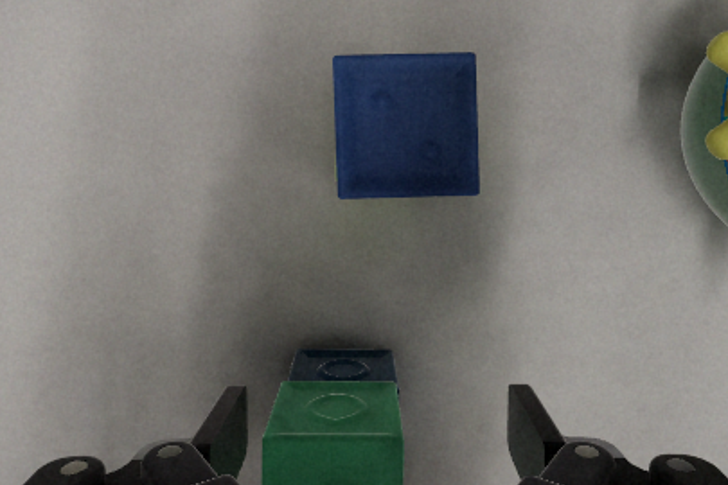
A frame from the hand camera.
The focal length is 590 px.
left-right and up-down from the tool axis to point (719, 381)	right 19.4 centimetres, down 5.3 centimetres
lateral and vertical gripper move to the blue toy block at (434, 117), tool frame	right 2.1 centimetres, up 9.2 centimetres
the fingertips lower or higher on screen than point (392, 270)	lower
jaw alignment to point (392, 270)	right 0.8 centimetres, up 1.2 centimetres
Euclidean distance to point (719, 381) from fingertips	24.9 centimetres
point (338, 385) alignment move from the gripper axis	left 1.8 centimetres, down 2.8 centimetres
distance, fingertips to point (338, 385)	8.9 centimetres
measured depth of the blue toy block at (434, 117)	21.8 centimetres
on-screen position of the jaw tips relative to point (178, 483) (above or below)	above
